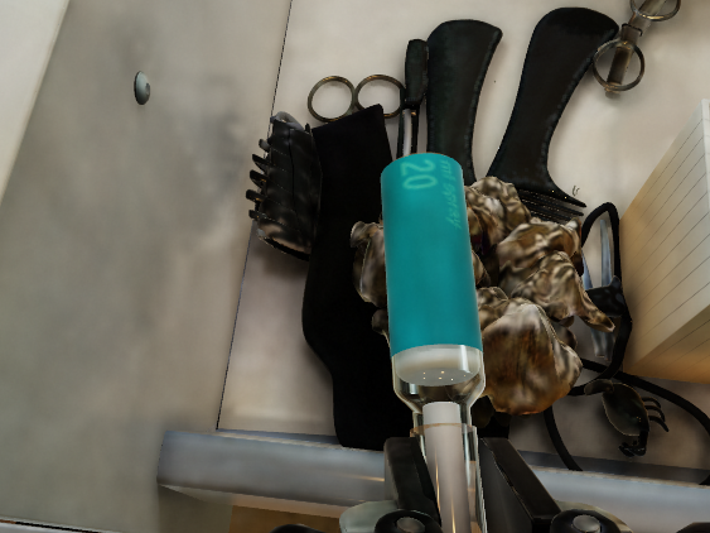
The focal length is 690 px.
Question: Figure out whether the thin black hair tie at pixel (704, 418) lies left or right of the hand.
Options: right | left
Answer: right

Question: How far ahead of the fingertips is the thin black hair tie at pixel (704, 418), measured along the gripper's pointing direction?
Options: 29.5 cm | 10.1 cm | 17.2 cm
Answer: 10.1 cm

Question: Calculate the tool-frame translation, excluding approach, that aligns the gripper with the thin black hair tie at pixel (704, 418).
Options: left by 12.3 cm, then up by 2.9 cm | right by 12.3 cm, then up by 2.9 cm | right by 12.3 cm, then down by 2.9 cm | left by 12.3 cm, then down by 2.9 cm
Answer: right by 12.3 cm, then down by 2.9 cm

